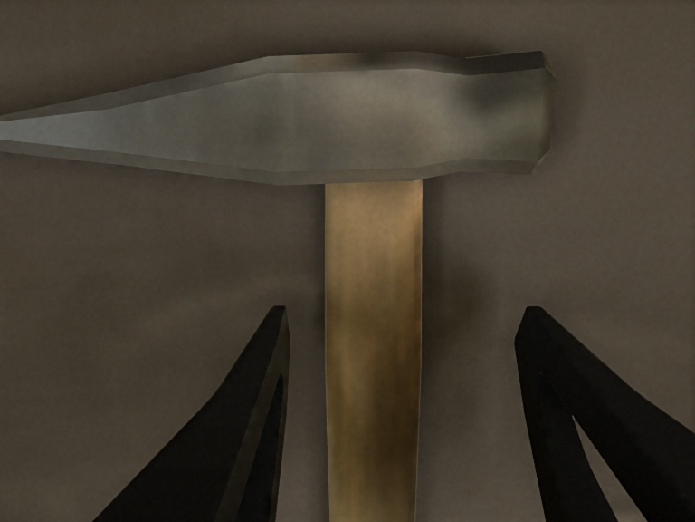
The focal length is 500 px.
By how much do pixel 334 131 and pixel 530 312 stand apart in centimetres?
5.9

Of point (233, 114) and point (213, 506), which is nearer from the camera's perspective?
point (213, 506)

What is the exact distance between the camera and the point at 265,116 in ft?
0.320

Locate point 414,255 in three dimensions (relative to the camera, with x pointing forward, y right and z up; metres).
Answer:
(0.117, 0.015, 0.001)

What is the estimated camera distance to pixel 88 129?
99 millimetres

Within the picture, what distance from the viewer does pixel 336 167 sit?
0.101 meters

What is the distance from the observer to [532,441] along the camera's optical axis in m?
0.113

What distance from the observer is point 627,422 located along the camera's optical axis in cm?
7.8

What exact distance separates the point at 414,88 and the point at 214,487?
7.6 cm

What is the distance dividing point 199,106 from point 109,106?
0.70 inches

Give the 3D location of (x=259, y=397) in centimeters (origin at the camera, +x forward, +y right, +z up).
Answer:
(8.6, -1.5, -2.3)

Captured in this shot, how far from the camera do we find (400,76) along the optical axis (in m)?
0.095

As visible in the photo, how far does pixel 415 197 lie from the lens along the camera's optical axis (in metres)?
0.113

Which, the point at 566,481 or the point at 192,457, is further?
the point at 566,481

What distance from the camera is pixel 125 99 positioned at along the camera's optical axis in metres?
0.098

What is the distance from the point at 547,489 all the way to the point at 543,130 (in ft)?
0.246

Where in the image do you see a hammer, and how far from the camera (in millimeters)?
(324, 126), 98 millimeters
